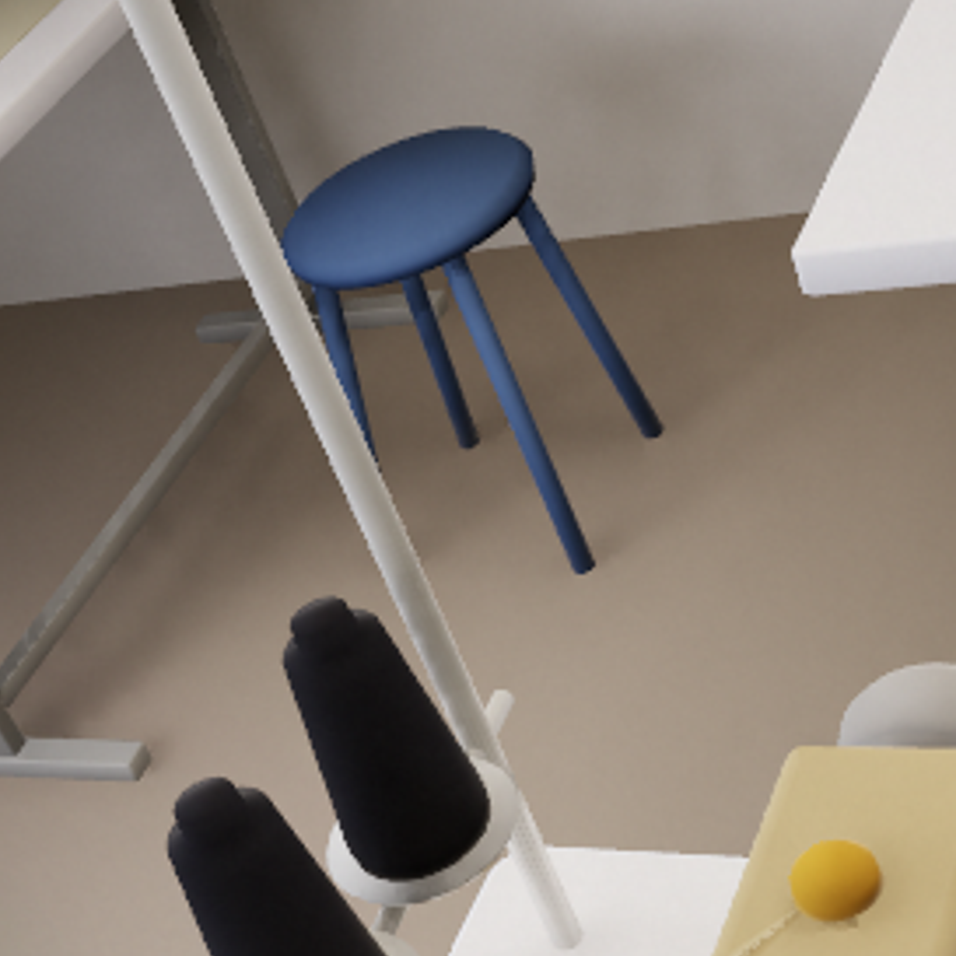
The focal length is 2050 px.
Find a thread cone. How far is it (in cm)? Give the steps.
Position in the image: (358, 670)
Edge pixels: (319, 773), (432, 700)
Size in pixels = sqrt((432 - 319)^2 + (773 - 700)^2) = 135 px
True size ≈ 5.4 cm
Depth = focal length * true size / size in pixels = 2050 * 5.4 / 135 = 82.0 cm
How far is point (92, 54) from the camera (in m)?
2.340
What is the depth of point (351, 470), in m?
0.809
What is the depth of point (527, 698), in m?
2.311
